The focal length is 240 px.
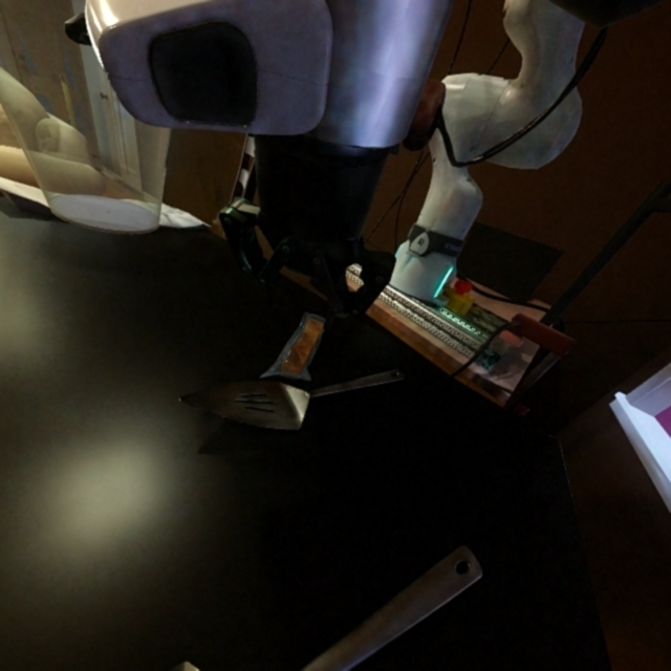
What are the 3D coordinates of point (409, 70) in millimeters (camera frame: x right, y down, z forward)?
(27, -98, 90)

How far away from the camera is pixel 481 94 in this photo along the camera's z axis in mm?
403

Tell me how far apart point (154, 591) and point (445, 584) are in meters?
0.174

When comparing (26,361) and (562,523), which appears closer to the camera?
(26,361)

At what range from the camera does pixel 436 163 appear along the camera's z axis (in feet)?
1.567

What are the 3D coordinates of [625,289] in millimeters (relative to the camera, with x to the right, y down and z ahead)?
(1267, -199, 1063)

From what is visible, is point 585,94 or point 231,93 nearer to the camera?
point 231,93

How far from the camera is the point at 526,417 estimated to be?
1434mm

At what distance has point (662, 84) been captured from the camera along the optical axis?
0.865m

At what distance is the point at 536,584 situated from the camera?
0.598 feet

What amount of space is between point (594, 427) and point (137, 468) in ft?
5.601

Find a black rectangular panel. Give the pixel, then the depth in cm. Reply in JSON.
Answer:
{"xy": [510, 260], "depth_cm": 100.2}

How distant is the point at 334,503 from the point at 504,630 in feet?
0.420

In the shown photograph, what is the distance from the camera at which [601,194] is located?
1.019m

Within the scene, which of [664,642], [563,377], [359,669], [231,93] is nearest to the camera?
[231,93]

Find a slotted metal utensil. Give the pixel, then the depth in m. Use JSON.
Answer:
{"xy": [293, 415], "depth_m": 0.237}

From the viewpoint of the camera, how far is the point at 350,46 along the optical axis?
7.9 centimetres

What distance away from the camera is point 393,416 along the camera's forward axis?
10.99 inches

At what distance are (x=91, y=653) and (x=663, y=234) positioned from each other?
1.732 metres
